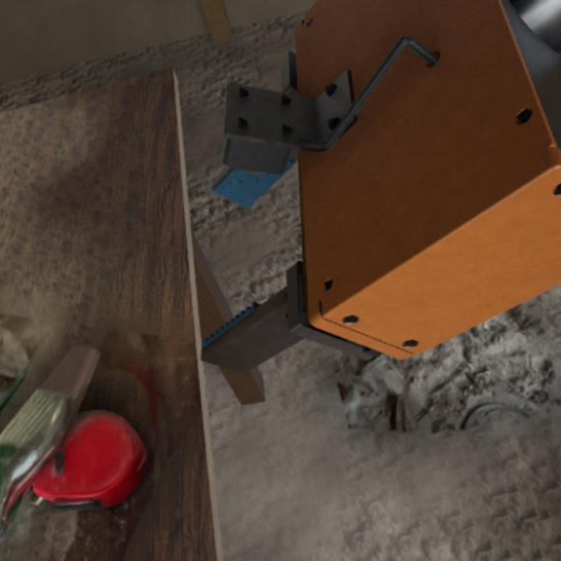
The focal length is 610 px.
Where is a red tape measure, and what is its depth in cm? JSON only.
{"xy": [98, 476], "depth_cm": 40.7}
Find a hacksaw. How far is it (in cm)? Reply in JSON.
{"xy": [68, 380], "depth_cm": 44.1}
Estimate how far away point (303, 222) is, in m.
0.222
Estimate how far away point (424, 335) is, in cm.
19.6
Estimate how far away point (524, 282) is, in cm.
17.2
